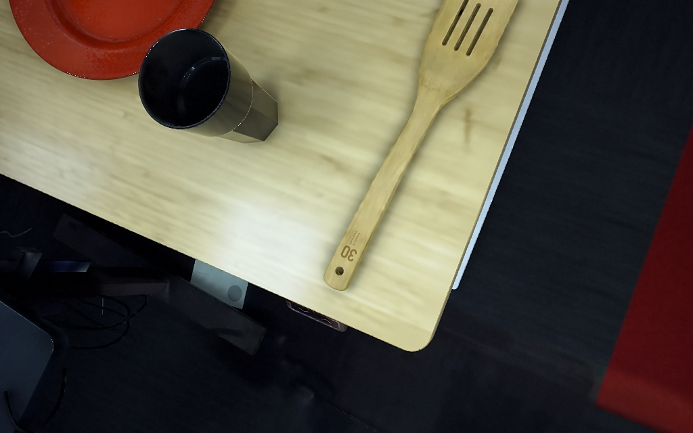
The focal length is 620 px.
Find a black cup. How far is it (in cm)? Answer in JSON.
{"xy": [208, 91], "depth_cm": 55.0}
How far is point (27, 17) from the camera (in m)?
0.639
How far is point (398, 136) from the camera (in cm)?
54.0
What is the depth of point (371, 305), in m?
0.547
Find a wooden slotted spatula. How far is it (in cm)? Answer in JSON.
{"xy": [449, 77], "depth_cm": 53.2}
